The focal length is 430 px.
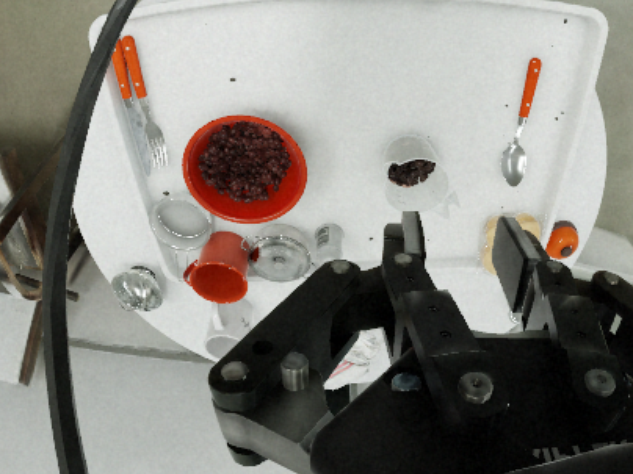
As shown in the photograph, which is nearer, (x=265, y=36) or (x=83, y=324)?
(x=265, y=36)

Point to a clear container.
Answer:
(403, 199)

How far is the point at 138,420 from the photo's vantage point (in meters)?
1.058

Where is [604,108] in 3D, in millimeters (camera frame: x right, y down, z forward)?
(985, -460, 1212)

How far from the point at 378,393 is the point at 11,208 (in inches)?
48.62

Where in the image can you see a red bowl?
(268, 208)

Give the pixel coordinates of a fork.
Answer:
(138,79)

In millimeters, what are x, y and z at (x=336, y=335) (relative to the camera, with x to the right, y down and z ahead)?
(6, 29, 126)

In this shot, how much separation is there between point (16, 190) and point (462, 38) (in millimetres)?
1199

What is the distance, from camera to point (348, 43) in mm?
480

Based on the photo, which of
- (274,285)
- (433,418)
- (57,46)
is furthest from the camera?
(57,46)

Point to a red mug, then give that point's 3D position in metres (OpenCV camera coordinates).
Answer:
(217, 287), at (-0.161, 0.080, 0.680)

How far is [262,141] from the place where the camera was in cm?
55.5

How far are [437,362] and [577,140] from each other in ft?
1.892

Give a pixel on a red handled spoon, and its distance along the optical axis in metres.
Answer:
(511, 174), 0.572 metres

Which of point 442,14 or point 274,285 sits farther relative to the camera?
point 274,285

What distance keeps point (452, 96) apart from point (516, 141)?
0.122 meters

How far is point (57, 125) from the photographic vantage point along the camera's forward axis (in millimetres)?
1326

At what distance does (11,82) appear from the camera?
120.3 cm

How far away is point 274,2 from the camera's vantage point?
0.448m

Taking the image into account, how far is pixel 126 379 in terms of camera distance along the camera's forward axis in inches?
45.33

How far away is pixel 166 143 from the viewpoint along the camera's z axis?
57.3cm
